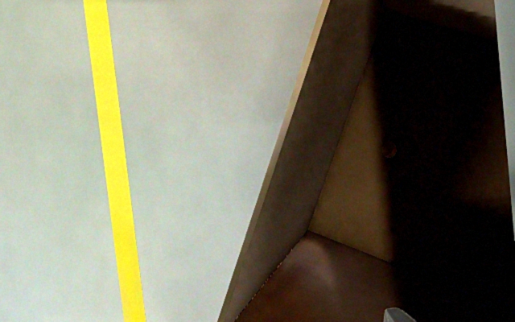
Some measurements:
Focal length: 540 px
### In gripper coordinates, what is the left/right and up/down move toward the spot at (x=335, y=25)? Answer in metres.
Right 0.083m and down 0.030m

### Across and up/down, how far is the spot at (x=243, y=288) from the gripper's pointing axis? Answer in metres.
Left 0.007m and down 0.272m

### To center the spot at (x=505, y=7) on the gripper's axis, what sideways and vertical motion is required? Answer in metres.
Right 0.058m and up 0.058m

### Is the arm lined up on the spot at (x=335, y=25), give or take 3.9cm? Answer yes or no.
No

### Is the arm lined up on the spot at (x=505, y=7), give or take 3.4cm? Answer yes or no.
No

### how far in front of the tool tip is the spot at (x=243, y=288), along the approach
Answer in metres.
0.348m

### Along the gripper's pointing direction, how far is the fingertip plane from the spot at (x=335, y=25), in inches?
17.0in

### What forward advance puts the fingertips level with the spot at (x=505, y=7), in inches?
1.7in

